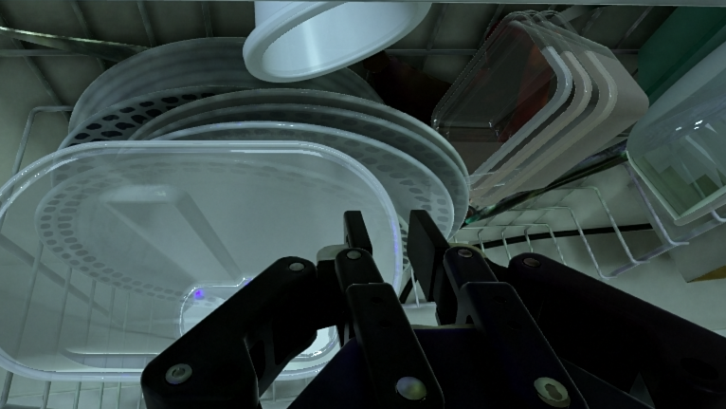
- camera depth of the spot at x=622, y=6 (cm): 27.8
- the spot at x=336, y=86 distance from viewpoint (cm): 26.4
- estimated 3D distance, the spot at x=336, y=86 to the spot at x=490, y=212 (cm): 21.4
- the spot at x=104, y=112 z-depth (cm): 20.5
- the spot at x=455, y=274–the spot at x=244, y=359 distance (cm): 6.5
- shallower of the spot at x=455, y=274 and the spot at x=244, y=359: spot at x=244, y=359
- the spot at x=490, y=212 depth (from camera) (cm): 40.1
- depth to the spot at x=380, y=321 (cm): 8.9
